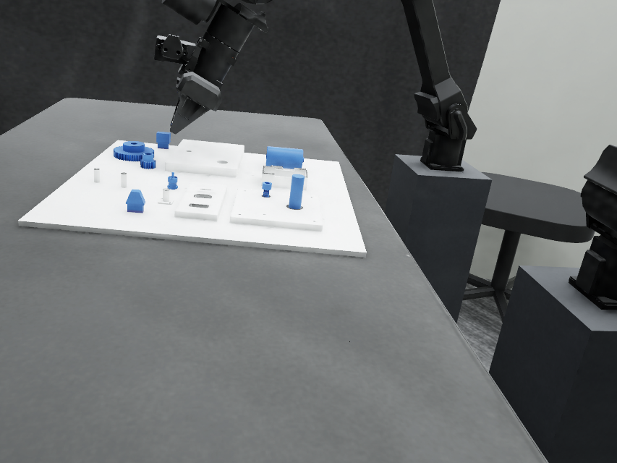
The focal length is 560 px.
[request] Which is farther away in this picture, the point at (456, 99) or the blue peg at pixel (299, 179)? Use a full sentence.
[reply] Given the point at (456, 99) and the blue peg at pixel (299, 179), the farther one from the lens is the point at (456, 99).
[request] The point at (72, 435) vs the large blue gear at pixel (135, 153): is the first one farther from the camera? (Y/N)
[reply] N
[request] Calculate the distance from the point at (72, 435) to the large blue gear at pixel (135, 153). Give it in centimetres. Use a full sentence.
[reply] Taking depth into account, the point at (72, 435) and the large blue gear at pixel (135, 153) are 58.7cm apart.
